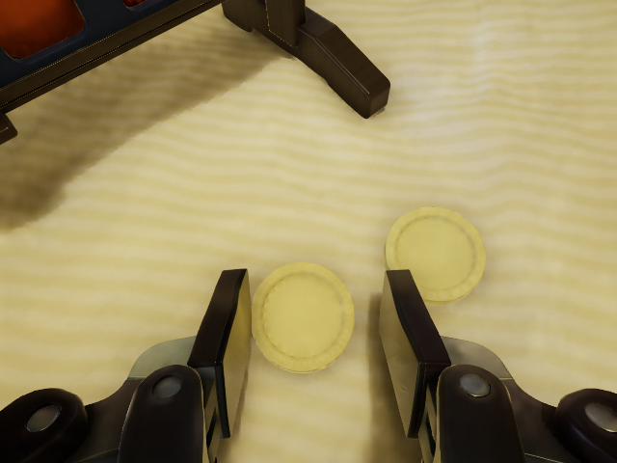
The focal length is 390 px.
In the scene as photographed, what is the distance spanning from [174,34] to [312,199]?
0.406 feet

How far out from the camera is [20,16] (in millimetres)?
107

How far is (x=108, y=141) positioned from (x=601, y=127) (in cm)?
18.9

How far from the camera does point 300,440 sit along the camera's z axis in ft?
0.358

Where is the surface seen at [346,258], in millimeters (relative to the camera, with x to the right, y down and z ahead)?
(13, 9, 132)

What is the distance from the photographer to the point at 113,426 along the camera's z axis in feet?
0.217

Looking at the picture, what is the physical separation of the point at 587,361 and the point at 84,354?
0.143 meters

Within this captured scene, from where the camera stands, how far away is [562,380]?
10.8cm

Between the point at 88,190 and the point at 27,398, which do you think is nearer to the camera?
the point at 27,398

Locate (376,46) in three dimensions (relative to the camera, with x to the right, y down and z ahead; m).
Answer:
(0.033, -0.089, 0.187)

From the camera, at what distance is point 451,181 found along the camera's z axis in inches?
5.67

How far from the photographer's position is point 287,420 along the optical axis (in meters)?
0.112

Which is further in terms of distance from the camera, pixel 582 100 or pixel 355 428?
pixel 582 100

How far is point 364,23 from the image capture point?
192 millimetres

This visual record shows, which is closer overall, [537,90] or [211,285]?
[211,285]

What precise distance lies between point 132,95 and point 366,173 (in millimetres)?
109

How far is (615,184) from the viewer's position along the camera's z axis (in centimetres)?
13.4
